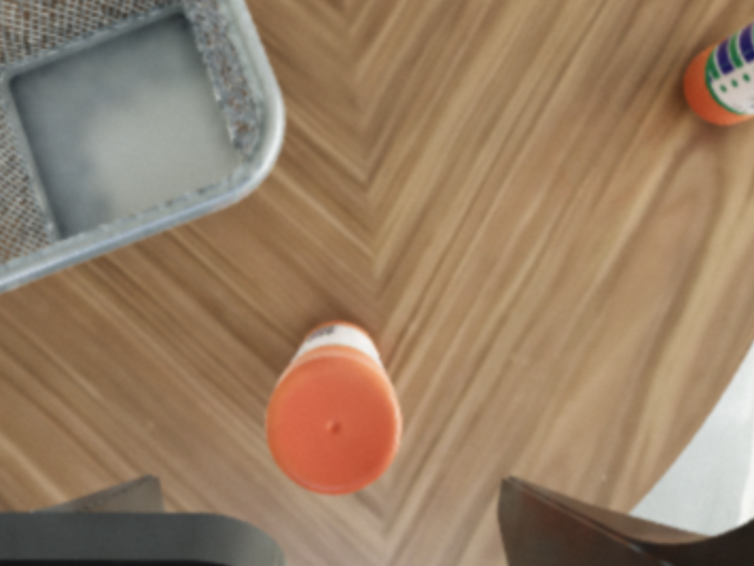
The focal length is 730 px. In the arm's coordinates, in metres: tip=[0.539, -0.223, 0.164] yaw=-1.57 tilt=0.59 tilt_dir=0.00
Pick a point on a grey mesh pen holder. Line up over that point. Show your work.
Grey mesh pen holder: at (75, 113)
Spot straight below the gripper: (335, 413)
Offset right in the picture ≈ -0.089 m
Offset up in the picture ≈ 0.101 m
Picture right, in the arm's axes = (cos(yaw), sin(yaw)) = (cos(-1.57), sin(-1.57)) = (0.001, -1.000)
Picture up, in the arm's axes = (-sin(yaw), cos(yaw)) = (1.000, 0.001)
Move = offset right · picture right + offset up · picture up = -0.089 · (0.001, -1.000) + 0.101 · (1.000, 0.001) = (0.101, 0.089) m
Target = tip + move = (0.539, -0.223) + (0.101, 0.089) = (0.640, -0.134) m
Length of the move = √(0.101² + 0.089²) = 0.135 m
Already lined up (within 0.02 m)? 0.135 ≥ 0.02, so no
